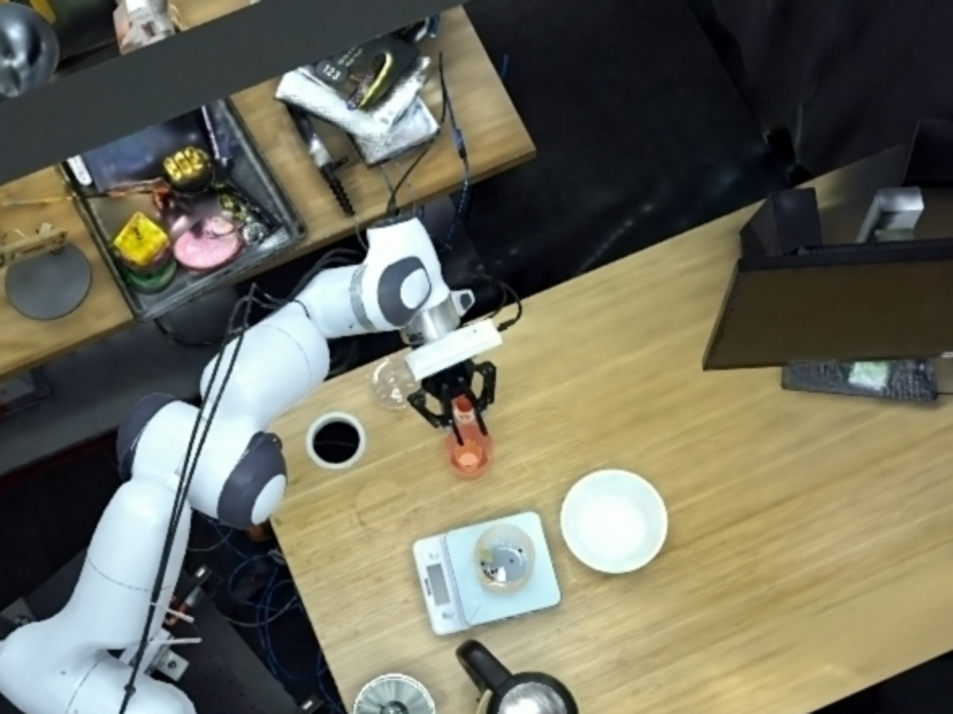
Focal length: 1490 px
- 0.3 m of clearance, enough for the white bowl at (611, 522)? Write 1 for yes and 0 for no.
- 1
- what's the real distance the white bowl at (611, 522) to the black monitor at (769, 320)
Round it. Use a full sentence.
- The segment joining the white bowl at (611, 522) and the black monitor at (769, 320) has a length of 0.4 m.
